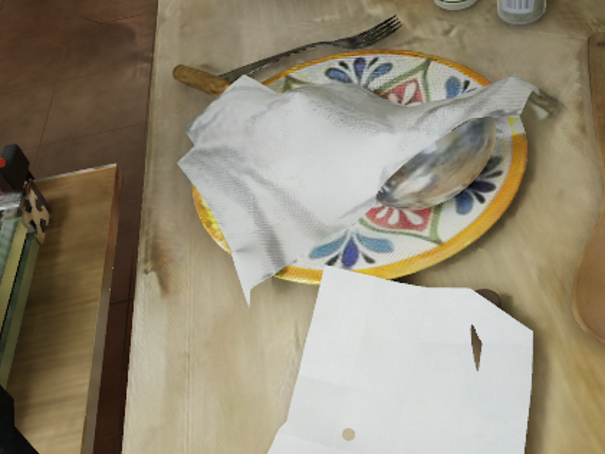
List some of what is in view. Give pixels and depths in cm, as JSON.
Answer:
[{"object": "white crumpled napkin", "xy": [306, 148], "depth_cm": 50.1}]

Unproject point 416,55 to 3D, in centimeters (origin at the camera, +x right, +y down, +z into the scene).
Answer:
(10.3, -15.6, 58.2)

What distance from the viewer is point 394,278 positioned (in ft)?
1.41

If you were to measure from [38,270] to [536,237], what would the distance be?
43.6 centimetres

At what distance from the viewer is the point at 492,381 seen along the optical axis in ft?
1.21

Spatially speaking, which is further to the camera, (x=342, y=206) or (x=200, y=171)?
(x=200, y=171)

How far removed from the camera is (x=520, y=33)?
0.60 metres

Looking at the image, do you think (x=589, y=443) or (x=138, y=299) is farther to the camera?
(x=138, y=299)

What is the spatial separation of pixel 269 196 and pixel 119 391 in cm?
117.6

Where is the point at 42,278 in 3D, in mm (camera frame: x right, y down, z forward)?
(-232, 46, 601)

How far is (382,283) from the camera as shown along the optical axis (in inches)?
16.71

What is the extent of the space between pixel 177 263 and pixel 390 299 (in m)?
0.17

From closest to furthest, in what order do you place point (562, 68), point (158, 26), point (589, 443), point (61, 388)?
point (589, 443), point (61, 388), point (562, 68), point (158, 26)

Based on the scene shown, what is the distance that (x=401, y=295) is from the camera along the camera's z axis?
16.56 inches

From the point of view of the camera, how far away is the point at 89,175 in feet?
2.24

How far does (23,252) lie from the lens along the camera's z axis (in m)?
0.60

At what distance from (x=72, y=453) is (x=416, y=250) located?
0.28m

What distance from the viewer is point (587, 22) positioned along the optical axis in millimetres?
594
